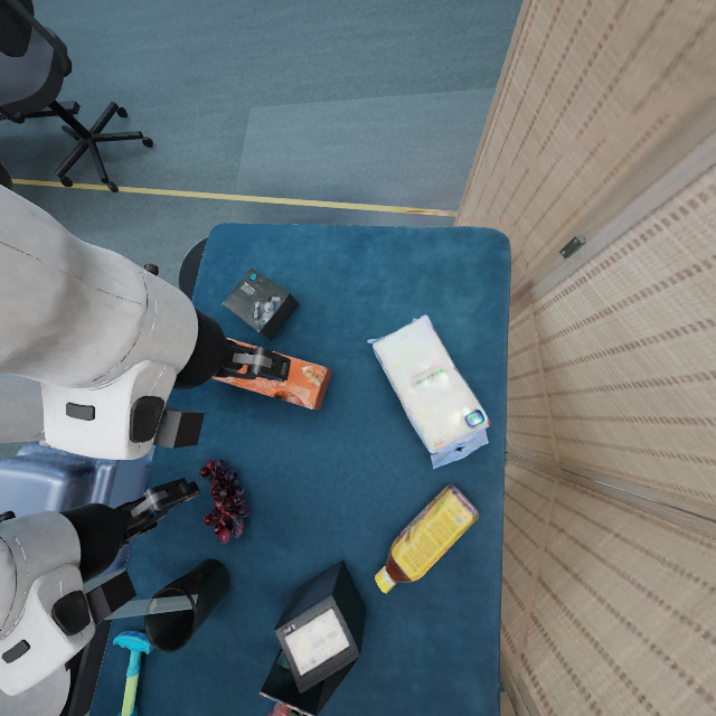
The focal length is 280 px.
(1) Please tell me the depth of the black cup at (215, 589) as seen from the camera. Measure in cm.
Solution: 48.5 cm
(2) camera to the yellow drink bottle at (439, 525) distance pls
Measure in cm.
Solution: 44.9 cm
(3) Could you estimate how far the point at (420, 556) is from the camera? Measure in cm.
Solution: 44.3 cm
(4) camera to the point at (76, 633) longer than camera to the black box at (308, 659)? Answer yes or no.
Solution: no
